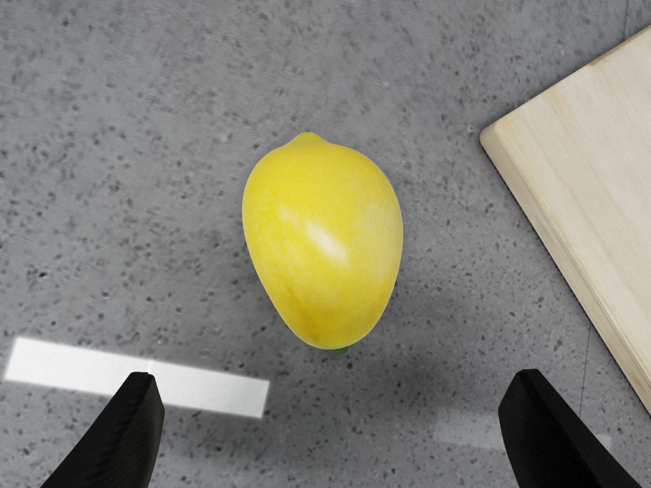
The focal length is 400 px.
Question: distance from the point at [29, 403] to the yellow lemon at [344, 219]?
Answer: The actual distance between the point at [29, 403] and the yellow lemon at [344, 219] is close to 0.153m.

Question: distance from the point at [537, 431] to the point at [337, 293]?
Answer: The actual distance between the point at [537, 431] and the point at [337, 293] is close to 0.070m.

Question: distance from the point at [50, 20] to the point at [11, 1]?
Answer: The actual distance between the point at [50, 20] and the point at [11, 1] is close to 0.017m.

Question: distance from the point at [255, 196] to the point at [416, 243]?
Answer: The actual distance between the point at [255, 196] and the point at [416, 243] is close to 0.099m.

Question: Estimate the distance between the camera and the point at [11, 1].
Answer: The distance from the camera to the point at [11, 1] is 0.180m.

